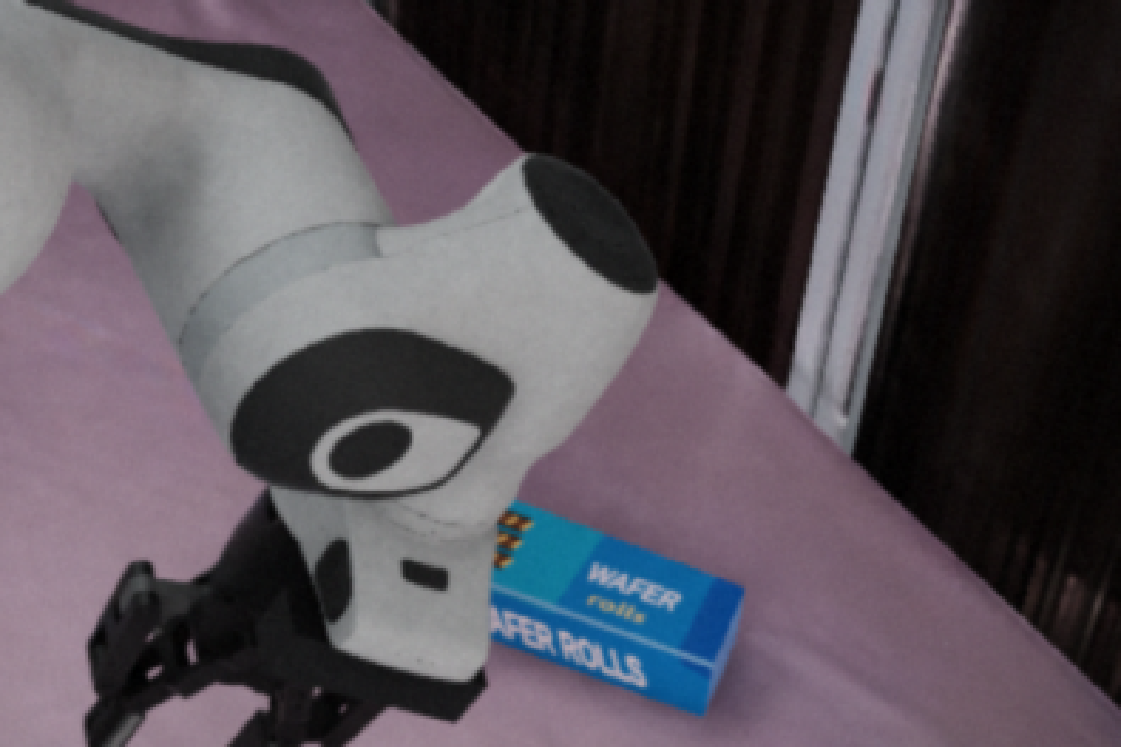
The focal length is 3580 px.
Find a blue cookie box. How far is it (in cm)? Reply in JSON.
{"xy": [611, 612], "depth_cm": 167.9}
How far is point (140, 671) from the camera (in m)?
1.51
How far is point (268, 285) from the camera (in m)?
1.29
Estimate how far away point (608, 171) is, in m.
2.04
